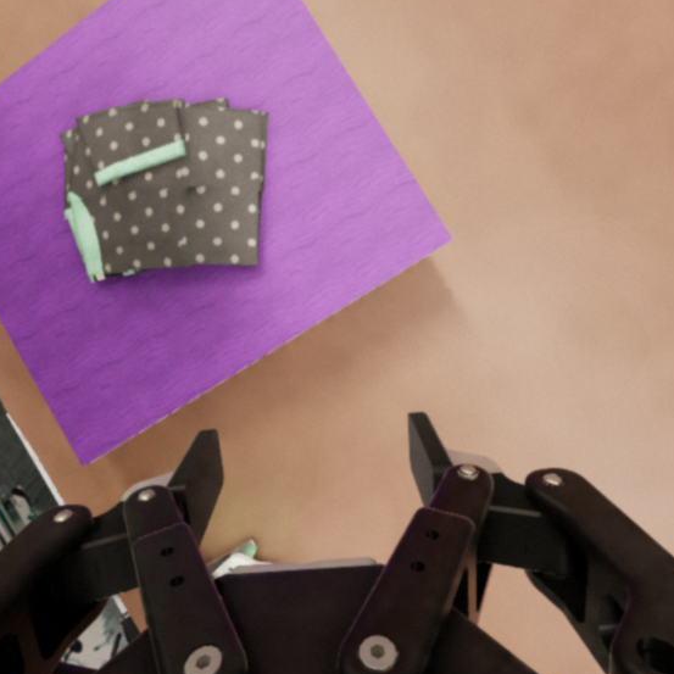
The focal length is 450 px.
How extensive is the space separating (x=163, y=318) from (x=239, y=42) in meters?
0.316

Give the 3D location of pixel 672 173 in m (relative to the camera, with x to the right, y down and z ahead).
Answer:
(0.394, -0.193, 0.539)

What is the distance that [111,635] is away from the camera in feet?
4.799

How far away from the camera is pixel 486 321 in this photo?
57.0 centimetres

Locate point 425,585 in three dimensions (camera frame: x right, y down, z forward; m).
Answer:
(0.015, 0.042, 0.078)

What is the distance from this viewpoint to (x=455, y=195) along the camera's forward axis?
0.565 metres

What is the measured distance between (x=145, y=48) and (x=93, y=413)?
0.421 meters

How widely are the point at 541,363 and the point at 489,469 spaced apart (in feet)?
1.602

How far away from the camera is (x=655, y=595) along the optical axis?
7.8 centimetres

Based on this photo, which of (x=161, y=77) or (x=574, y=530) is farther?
(x=161, y=77)

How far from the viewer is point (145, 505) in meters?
0.112

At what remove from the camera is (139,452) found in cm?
62.5

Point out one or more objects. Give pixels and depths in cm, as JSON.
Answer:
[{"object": "board", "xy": [306, 272], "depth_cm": 48.6}]

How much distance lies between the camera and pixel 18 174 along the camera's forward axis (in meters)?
0.513

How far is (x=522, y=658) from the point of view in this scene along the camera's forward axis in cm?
58.9

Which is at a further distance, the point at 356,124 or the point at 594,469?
the point at 594,469

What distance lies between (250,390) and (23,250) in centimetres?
31.9

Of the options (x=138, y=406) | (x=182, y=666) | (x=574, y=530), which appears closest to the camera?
(x=182, y=666)
